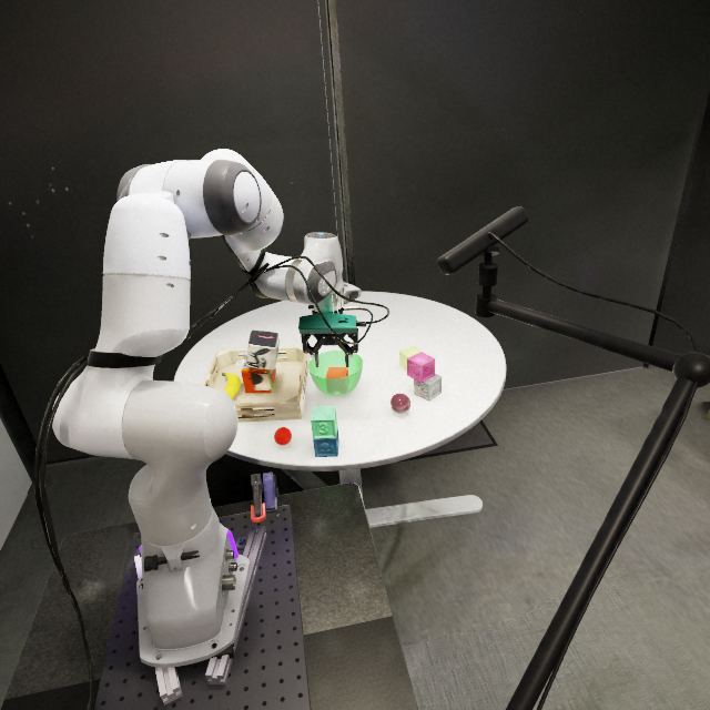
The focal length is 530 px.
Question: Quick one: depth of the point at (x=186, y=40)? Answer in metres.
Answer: ~1.72 meters

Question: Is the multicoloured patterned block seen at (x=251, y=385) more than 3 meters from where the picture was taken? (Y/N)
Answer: N

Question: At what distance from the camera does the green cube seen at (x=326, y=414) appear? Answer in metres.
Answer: ~1.21 meters

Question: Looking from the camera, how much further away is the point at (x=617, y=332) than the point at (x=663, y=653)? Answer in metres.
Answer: ~1.12 meters

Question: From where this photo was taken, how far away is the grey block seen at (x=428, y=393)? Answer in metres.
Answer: ~1.40 meters

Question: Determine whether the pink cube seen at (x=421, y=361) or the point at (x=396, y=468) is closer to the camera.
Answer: the pink cube seen at (x=421, y=361)

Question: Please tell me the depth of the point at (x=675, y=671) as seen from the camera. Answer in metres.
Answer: ~1.49 meters

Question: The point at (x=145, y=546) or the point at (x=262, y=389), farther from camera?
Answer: the point at (x=262, y=389)

